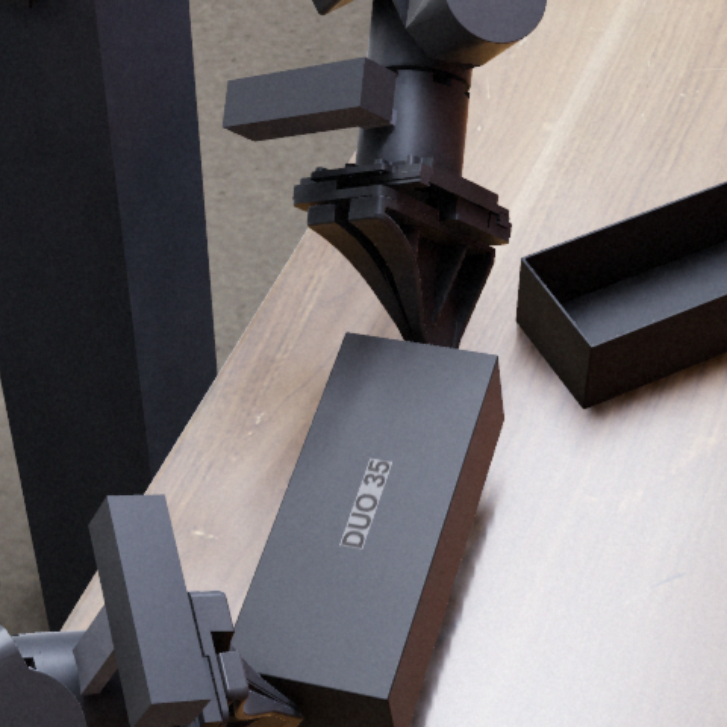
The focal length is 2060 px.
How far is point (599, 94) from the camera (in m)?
1.332
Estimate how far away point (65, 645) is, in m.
0.862
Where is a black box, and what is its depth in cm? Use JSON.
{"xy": [350, 555], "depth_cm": 99.0}
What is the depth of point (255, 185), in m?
2.538
